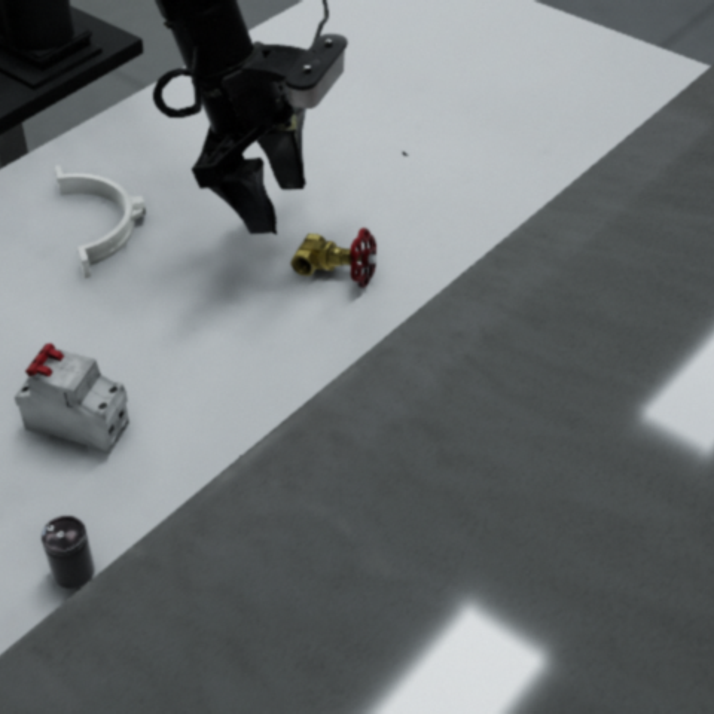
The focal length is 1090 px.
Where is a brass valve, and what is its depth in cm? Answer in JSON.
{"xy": [313, 250], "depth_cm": 95.5}
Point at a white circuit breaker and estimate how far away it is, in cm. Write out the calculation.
Location: (67, 406)
Edges: (25, 382), (129, 419)
Span in the image = sqrt((129 - 25)**2 + (419 - 382)**2) = 110 px
Physical span ~ 8.6 cm
Depth = focal length * physical span / span in the image = 1090 * 8.6 / 110 = 85.2 cm
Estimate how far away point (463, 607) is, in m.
0.624
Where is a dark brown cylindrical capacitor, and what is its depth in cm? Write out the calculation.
Location: (67, 540)
Edges: (59, 516), (77, 588)
Span in the image = sqrt((77 - 59)**2 + (588 - 516)**2) = 74 px
Physical span ~ 5.3 cm
Depth = focal length * physical span / span in the image = 1090 * 5.3 / 74 = 78.1 cm
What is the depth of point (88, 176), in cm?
104.1
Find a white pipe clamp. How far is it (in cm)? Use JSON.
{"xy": [76, 185], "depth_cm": 104.7}
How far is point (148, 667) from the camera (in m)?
0.599
